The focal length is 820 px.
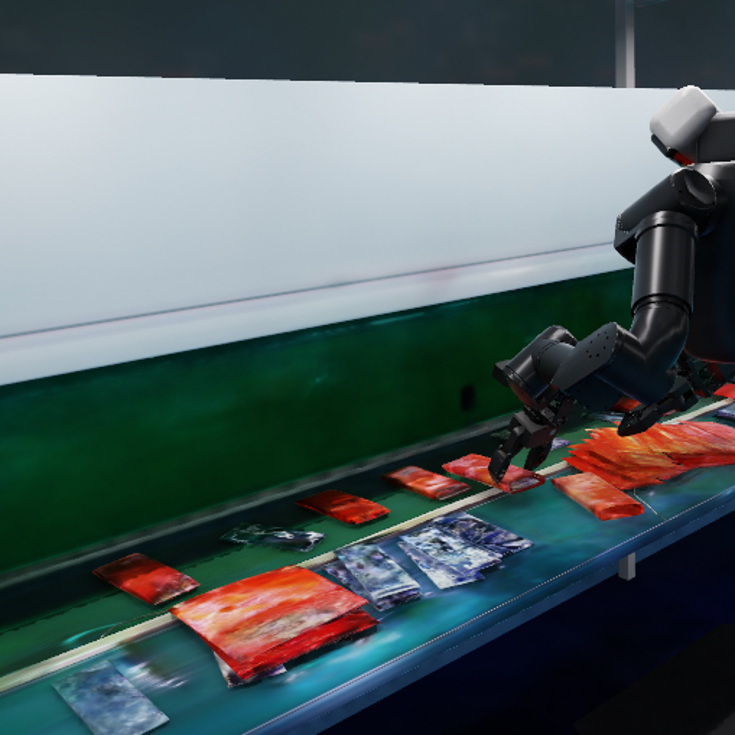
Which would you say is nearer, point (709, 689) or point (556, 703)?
point (709, 689)

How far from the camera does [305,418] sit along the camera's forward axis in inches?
71.92

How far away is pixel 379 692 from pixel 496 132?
1.516 m

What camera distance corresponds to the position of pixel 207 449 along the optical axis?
5.543 ft

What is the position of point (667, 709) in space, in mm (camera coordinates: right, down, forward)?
(607, 692, 1647)

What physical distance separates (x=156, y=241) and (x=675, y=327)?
0.745 meters

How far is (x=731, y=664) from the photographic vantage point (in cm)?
177.9

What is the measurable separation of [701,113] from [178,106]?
0.881 meters

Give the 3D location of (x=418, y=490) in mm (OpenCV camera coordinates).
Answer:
(105, 255, 1699)

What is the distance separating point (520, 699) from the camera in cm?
216.6

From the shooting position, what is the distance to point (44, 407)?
4.859 ft

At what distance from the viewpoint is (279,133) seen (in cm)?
129.3

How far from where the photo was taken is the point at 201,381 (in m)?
1.662

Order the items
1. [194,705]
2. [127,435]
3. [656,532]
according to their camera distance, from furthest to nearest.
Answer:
[127,435] → [656,532] → [194,705]

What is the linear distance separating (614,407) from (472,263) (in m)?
0.828

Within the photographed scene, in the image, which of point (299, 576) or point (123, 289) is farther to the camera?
point (299, 576)

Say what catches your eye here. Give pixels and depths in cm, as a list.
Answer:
- orange-red rectangular slab (276,597): 126.7 cm
- blue-grey rectangular slab (110,703): 105.3 cm
- orange-red sleeve (594,491): 159.6 cm
- red streaked sleeve (425,487): 169.7 cm

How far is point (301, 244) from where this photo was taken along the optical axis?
134.2 cm
